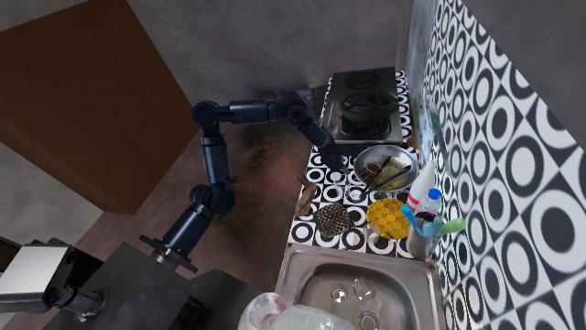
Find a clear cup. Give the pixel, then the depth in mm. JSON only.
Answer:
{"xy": [343, 180], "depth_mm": 986}

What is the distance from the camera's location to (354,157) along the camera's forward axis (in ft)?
3.740

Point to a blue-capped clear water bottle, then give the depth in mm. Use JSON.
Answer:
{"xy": [424, 201], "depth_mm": 700}

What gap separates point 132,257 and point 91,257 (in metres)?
0.178

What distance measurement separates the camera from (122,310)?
1.822ft

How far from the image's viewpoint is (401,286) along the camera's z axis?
73.3cm

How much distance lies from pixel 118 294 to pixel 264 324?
0.528 m

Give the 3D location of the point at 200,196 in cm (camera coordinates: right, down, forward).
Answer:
(-32.7, 11.2, 82.1)

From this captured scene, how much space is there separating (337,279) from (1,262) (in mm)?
908

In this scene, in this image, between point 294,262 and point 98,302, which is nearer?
point 98,302

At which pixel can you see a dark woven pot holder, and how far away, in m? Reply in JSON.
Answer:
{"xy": [341, 221], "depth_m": 0.919}

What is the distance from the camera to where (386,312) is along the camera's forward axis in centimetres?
74.9

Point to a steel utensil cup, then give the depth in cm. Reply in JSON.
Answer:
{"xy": [418, 245], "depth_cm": 70.2}

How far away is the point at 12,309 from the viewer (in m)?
0.410

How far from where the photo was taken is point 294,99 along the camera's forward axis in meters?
0.701

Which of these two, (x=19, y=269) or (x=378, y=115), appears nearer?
(x=19, y=269)

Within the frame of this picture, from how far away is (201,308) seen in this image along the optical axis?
46.56 inches

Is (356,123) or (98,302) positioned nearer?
(98,302)

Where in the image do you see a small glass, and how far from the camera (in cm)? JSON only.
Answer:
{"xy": [338, 293], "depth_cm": 80.8}

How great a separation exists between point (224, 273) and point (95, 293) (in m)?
0.787

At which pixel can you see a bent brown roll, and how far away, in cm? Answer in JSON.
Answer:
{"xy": [302, 203], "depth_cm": 96.5}

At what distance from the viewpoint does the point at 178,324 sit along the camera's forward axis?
1.087 meters

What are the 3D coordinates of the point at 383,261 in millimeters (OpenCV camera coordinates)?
(306, 328, 785)
